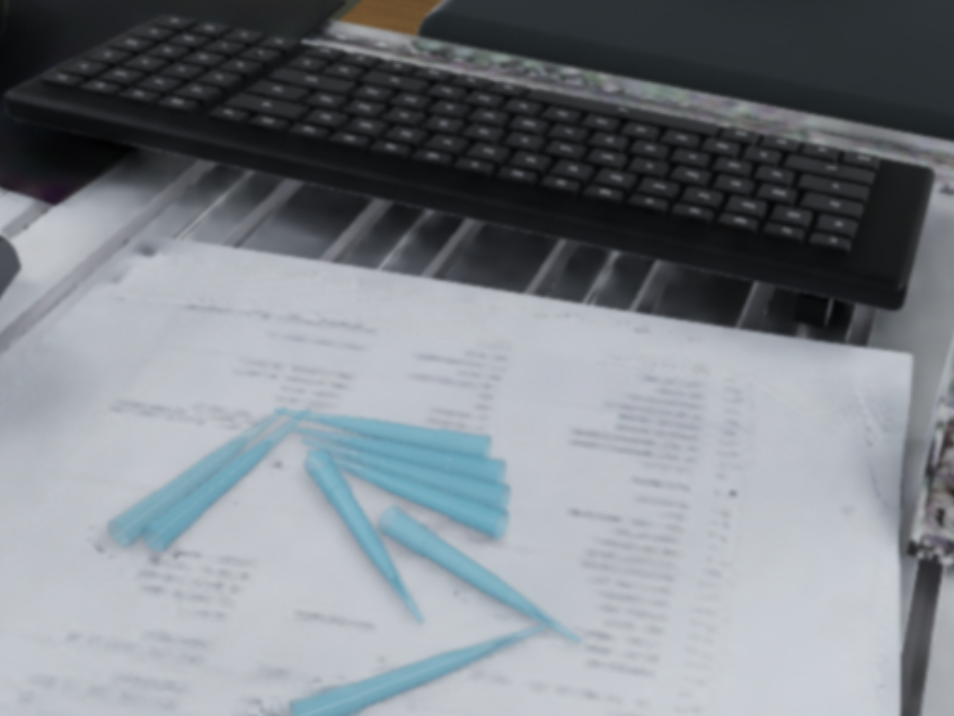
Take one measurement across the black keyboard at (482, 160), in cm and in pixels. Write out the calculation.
Actual size ≈ 35.5 cm
Opposite edges: (59, 66), (915, 256)
Size in pixels = √((915 - 59)² + (256 - 66)²) = 877 px
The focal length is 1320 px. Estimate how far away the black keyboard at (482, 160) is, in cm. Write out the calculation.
Distance = focal length × actual size / size in pixels = 1320 × 35.5 / 877 = 53.4 cm
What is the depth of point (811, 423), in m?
0.45
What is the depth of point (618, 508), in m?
0.41
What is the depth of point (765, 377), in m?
0.46
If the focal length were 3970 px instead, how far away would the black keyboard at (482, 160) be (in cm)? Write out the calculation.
Distance = focal length × actual size / size in pixels = 3970 × 35.5 / 877 = 160.7 cm
